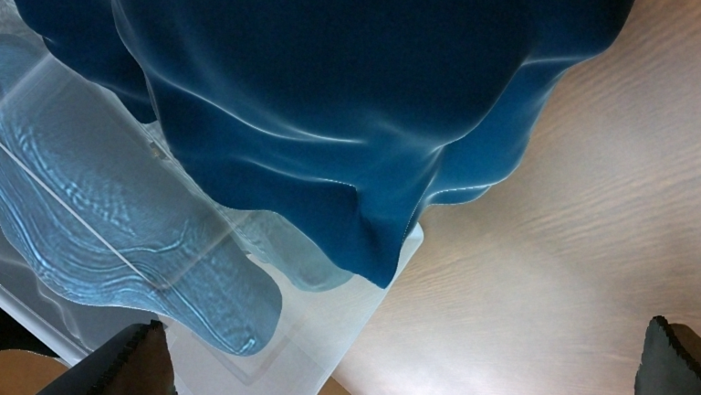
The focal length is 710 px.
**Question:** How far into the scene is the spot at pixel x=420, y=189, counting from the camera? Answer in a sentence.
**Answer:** It's roughly 6.0 inches from the lens.

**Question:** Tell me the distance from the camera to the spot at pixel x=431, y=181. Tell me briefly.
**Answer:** About 6.2 inches.

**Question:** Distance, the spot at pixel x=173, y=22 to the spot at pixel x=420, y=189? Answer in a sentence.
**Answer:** That's roughly 2.4 inches.

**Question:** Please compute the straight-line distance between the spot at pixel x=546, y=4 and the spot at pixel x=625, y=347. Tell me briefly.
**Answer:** Around 8.6 inches, point to point.

